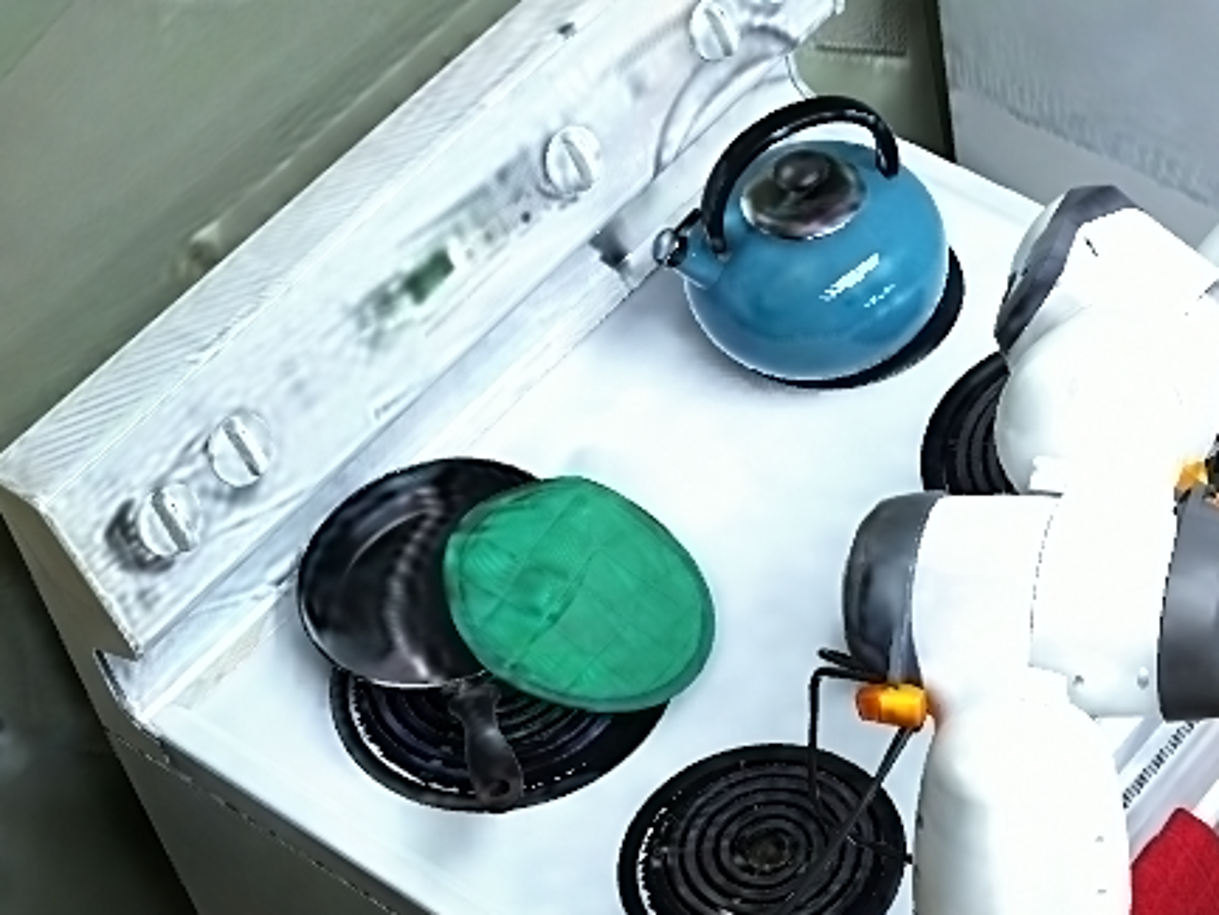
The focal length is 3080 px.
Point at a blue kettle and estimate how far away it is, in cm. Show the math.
Position in the image: (820, 285)
Edges: (734, 141), (889, 357)
Span in pixels = √((889 - 734)² + (357 - 141)²) = 266 px
Real span ≈ 19.9 cm
Distance from the camera = focal length × real span / span in pixels = 3080 × 19.9 / 266 = 230.4 cm
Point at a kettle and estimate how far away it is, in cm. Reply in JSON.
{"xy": [829, 204], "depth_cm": 224.4}
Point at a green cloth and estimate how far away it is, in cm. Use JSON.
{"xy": [620, 598], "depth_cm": 215.7}
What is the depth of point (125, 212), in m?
2.124
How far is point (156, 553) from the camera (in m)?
2.039
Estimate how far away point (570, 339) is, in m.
2.359
